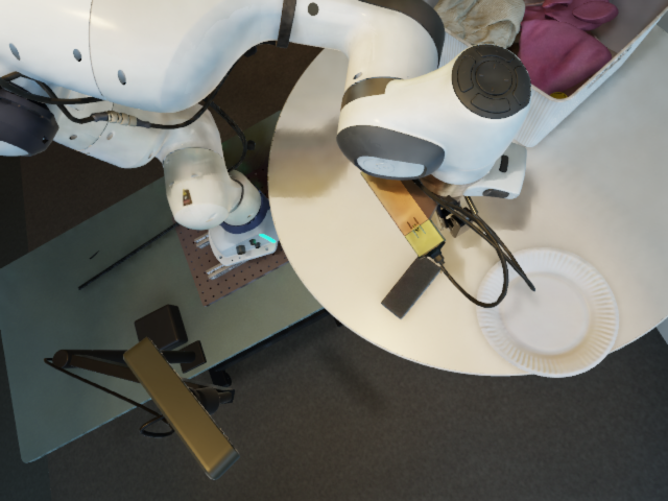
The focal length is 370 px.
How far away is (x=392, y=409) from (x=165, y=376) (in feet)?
4.85

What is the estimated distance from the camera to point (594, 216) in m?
0.69

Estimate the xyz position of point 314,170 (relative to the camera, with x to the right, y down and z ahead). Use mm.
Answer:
(-44, -183, 841)

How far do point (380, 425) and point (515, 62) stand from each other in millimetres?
1666

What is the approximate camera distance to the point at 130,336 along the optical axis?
3.470ft

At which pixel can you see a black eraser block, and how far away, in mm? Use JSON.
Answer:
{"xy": [418, 276], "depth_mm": 701}

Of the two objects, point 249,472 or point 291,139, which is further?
point 249,472

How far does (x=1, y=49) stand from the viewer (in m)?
0.29

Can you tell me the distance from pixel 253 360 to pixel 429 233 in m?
1.62

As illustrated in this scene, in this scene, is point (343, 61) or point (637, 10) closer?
point (637, 10)

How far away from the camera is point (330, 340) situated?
5.975 ft

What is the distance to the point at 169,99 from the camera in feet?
1.07

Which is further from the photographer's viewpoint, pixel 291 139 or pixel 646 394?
pixel 646 394

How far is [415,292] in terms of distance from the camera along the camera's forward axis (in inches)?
27.30

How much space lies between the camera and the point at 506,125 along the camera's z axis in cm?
31.1

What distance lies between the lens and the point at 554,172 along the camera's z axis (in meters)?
0.73

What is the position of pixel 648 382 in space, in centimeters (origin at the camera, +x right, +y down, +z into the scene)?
(128.6, 54.0, 150.1)

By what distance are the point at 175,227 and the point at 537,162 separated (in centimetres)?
96.4
